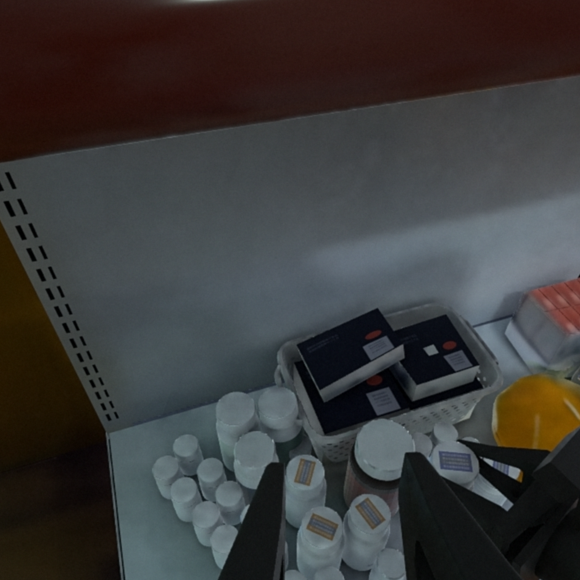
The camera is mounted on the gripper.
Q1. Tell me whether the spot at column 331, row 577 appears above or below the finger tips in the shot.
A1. below

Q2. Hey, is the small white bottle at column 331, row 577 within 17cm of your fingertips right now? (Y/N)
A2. N

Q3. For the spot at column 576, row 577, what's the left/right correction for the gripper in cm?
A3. right 17.0

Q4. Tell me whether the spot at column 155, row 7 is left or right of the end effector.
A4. left

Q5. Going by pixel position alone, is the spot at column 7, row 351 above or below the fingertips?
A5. above

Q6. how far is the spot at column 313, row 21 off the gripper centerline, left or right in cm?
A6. left 0.6

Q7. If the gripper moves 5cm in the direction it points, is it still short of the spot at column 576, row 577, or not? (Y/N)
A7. Y

